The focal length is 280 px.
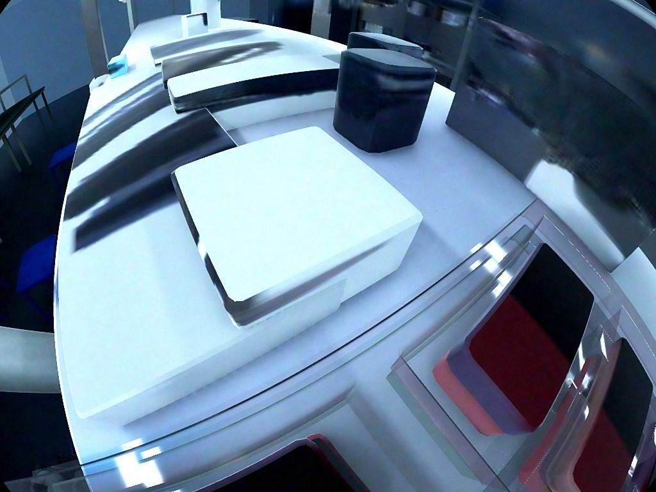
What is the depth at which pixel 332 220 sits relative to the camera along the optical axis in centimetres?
11.9

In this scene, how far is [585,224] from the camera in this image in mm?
196

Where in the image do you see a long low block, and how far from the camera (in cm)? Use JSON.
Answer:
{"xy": [236, 104], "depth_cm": 23.9}

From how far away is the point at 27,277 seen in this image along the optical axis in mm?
795

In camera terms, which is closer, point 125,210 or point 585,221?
point 125,210

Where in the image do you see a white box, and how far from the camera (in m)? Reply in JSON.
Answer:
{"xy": [295, 238], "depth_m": 0.111}

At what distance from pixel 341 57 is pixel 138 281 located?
23.4 centimetres

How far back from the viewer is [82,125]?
208mm

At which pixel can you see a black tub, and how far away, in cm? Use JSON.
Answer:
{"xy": [389, 101], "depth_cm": 20.2}

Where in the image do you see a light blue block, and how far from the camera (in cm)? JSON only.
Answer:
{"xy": [116, 65], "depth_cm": 41.4}

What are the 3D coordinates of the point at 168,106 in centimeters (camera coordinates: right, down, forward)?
(-16.4, -14.4, 22.7)

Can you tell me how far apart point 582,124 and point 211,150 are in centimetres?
32.6

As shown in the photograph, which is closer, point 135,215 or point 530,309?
point 530,309

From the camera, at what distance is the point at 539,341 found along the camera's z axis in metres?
0.091

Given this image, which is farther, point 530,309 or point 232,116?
point 232,116

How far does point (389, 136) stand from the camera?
0.763ft

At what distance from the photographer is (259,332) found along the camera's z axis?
106 mm

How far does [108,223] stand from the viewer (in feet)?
0.421

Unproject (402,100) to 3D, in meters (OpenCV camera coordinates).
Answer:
(0.063, -0.123, 0.207)

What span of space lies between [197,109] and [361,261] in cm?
21.8

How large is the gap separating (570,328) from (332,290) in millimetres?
122
